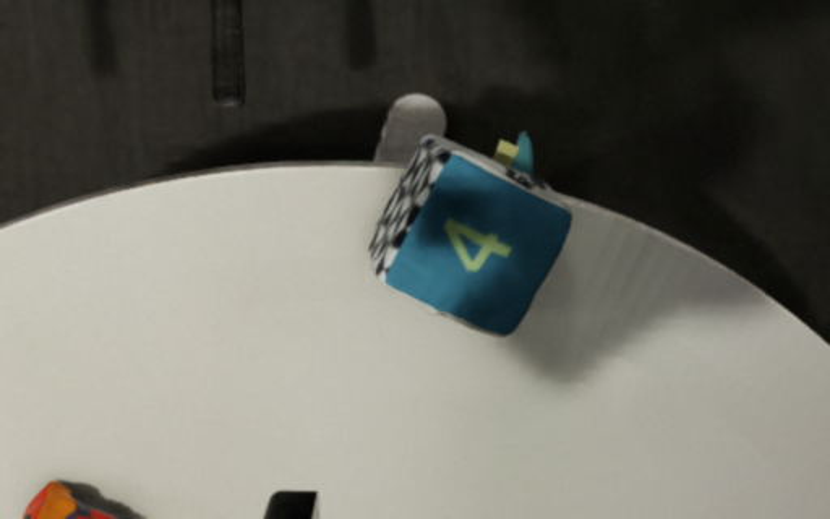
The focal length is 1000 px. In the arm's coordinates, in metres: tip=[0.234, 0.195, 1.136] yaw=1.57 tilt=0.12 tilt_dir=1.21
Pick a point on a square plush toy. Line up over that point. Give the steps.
Square plush toy: at (453, 263)
Spot straight below the gripper: (329, 67)
Error right in the picture ~ 0.034 m
Error up in the picture ~ -0.046 m
Picture right, in the arm's axes = (cos(yaw), sin(yaw)) = (cos(1.57), sin(1.57)) = (0.001, 1.000)
Picture up, in the arm's axes = (-sin(yaw), cos(yaw)) = (-1.000, 0.001)
Move = error right * picture right + error up * picture up = 0.034 * (0.001, 1.000) + (-0.046) * (-1.000, 0.001) = (0.046, 0.034) m
Goal = tip + move = (0.234, 0.195) + (0.046, 0.034) = (0.280, 0.229) m
Distance to move = sqrt(0.046**2 + 0.034**2) = 0.057 m
Lined up before moving (within 0.02 m)? 0.057 >= 0.02, so no
